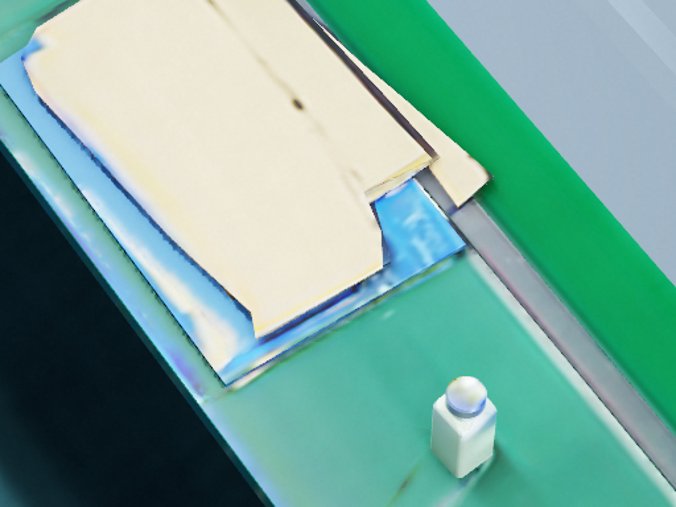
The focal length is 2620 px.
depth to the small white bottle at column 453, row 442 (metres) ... 2.56
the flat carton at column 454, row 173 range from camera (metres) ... 2.78
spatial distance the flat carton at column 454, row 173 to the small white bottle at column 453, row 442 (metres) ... 0.35
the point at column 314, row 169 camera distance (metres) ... 2.77
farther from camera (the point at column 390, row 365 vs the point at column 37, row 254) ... point at column 37, row 254
